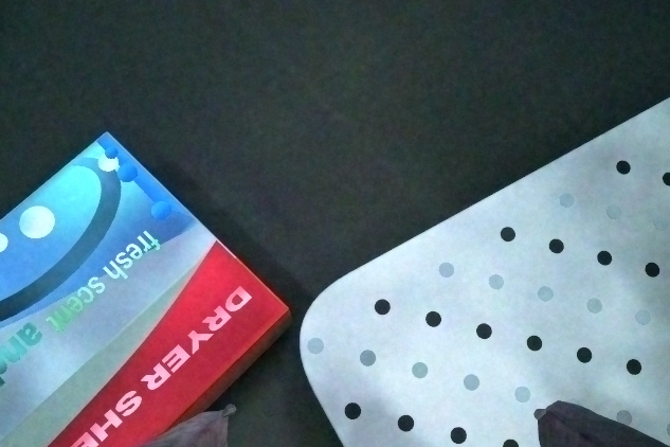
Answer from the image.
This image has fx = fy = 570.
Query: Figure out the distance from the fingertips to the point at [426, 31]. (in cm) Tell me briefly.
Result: Close to 17.5 cm.
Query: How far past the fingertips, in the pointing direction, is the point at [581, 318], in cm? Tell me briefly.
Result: The point at [581, 318] is 7.2 cm ahead.
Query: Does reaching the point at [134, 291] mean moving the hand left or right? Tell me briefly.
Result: I'm going with left.
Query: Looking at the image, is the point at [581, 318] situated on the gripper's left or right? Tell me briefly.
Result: right
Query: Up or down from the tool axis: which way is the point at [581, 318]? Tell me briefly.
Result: It's down.
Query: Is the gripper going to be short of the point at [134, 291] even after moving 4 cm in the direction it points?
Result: yes
